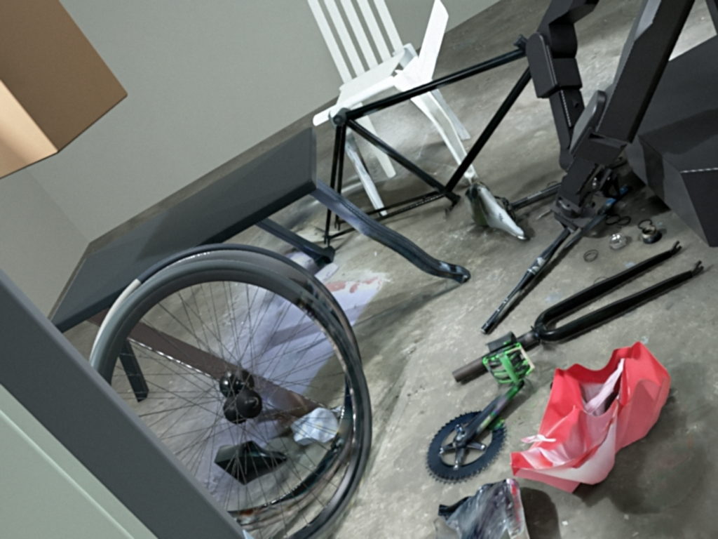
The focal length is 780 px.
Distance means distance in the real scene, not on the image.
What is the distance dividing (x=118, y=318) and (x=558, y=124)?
122.2 centimetres

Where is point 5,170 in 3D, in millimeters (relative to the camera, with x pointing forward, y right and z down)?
(1673, -761, -214)

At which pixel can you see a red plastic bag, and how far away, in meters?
(576, 434), 1.372 meters

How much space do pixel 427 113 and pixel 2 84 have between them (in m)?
1.452

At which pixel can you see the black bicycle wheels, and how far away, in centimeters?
[285, 288], 183.6 centimeters

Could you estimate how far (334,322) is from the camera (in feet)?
6.153

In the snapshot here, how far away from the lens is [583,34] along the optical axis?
3275 mm

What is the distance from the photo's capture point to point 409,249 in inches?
85.63

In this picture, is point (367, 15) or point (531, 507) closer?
point (531, 507)

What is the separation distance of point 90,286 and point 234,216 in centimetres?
53.9

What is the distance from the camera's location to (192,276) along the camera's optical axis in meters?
1.709

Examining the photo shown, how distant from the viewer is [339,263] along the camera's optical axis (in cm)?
276.5

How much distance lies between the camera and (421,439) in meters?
1.798

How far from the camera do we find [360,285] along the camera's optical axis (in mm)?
2553

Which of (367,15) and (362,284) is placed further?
(367,15)

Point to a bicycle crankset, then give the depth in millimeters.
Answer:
[467,436], 1684 millimeters

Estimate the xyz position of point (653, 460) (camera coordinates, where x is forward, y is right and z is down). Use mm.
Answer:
(1421, 540, 349)

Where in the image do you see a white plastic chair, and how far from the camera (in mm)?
[377,83], 2712 mm

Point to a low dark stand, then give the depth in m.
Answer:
[289,166], 2.222 m

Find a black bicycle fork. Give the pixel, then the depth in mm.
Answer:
(543, 319), 1853 mm

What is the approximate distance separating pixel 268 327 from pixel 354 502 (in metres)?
1.014

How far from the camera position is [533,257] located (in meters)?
2.151

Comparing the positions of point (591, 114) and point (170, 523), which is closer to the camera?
point (170, 523)
